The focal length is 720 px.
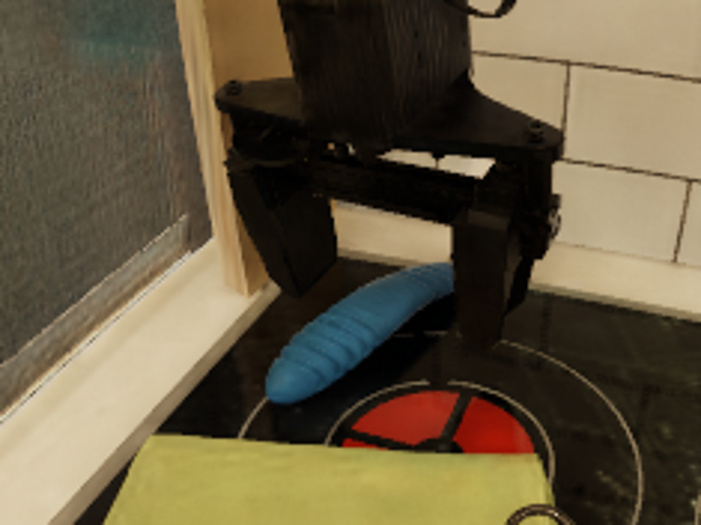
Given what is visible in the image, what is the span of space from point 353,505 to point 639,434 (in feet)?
0.265

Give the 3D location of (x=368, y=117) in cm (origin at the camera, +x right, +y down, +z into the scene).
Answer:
(0.4, -3.3, 16.3)

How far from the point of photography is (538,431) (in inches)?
7.24

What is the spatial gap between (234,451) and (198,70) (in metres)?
0.118

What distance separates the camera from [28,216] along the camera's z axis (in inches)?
14.99

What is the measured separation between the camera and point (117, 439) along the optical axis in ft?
0.644

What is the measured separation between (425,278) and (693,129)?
11.1 centimetres

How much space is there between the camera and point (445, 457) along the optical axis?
171 mm

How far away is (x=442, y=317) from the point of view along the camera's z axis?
231 mm

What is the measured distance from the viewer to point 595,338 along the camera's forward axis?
8.51 inches

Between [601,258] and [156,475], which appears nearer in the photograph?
[156,475]

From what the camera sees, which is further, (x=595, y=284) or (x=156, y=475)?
(x=595, y=284)

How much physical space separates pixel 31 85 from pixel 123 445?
0.265 meters

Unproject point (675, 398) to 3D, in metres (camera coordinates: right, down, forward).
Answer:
(0.094, 0.038, 0.189)

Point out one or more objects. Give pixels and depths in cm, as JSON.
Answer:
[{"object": "blue-handled spoon", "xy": [419, 284], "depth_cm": 22.4}]

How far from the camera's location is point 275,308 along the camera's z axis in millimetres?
242

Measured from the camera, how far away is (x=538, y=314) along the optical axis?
229mm
